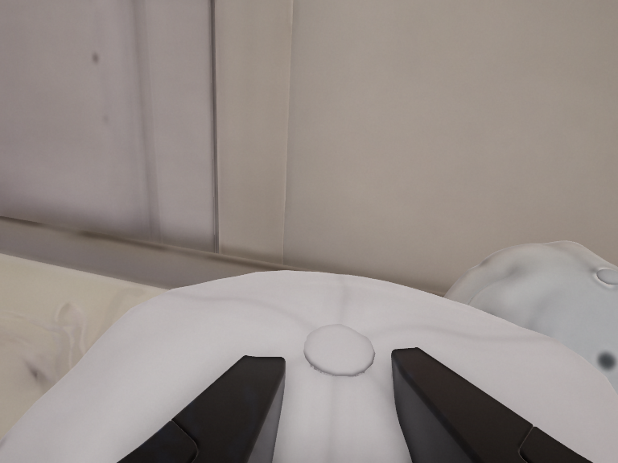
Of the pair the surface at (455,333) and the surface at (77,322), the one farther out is the surface at (77,322).
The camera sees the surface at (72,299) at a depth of 0.52m.
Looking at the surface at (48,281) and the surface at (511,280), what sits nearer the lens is the surface at (511,280).
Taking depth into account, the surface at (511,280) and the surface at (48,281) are 0.38m apart.
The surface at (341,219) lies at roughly 0.58m from the camera.
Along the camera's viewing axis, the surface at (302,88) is 0.53m out.
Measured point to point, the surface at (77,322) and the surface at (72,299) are 0.03m apart.
